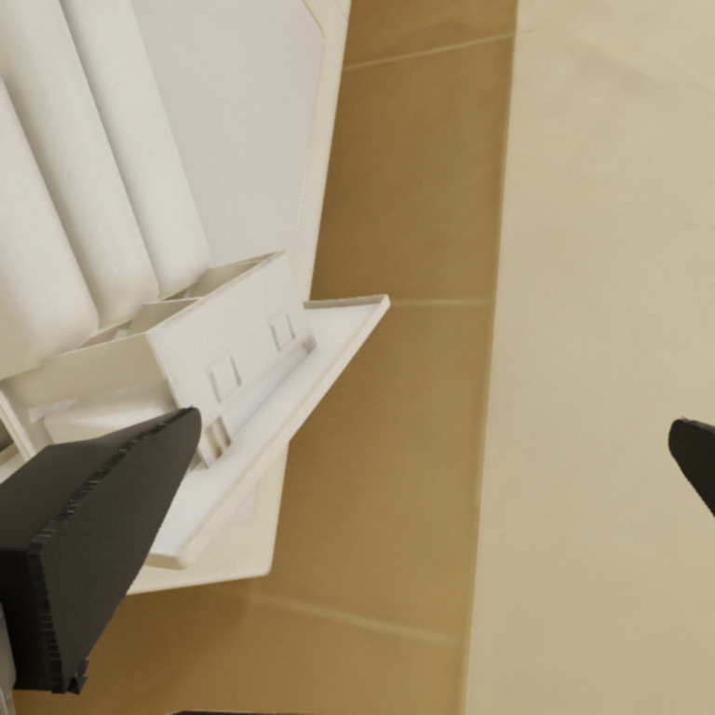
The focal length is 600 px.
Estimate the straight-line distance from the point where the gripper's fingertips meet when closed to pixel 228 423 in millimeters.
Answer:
122

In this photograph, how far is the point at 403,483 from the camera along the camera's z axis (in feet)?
1.80

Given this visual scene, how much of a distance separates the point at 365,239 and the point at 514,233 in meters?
0.16

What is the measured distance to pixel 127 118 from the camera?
9.54 inches

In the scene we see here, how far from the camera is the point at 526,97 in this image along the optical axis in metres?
0.60

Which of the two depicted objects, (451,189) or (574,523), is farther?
(451,189)

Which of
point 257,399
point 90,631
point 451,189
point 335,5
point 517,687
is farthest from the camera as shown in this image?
point 451,189

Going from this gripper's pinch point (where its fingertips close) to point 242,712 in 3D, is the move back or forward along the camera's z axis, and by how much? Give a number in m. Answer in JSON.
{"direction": "back", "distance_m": 0.090}

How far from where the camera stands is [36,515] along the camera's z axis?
0.07 m

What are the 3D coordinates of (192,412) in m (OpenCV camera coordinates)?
(-0.033, 0.011, 0.119)

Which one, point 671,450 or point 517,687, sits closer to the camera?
point 671,450

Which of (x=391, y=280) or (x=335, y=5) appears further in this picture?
(x=391, y=280)

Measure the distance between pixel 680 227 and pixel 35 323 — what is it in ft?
1.65

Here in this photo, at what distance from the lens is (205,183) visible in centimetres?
37.2

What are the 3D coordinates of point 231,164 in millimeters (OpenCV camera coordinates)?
(-84, -128, 395)

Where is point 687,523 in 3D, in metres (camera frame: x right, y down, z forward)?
(0.250, 0.126, 0.450)

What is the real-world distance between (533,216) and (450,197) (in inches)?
3.51

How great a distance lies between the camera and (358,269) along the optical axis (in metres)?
0.63

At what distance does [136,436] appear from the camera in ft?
0.32

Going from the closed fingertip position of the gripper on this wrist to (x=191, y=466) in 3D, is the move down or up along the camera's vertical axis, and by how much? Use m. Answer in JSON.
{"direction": "down", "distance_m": 0.030}

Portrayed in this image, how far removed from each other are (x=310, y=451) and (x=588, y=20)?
516 millimetres

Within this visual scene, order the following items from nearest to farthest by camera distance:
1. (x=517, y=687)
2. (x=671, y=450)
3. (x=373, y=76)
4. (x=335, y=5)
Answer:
(x=671, y=450) < (x=517, y=687) < (x=335, y=5) < (x=373, y=76)

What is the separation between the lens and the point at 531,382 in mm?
526

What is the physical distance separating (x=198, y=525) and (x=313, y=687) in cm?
41.4

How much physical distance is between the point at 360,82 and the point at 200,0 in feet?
1.19

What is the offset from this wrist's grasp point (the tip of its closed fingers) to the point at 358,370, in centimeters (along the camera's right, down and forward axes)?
(-1.4, 0.1, 46.4)

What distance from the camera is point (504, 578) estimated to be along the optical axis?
0.49m
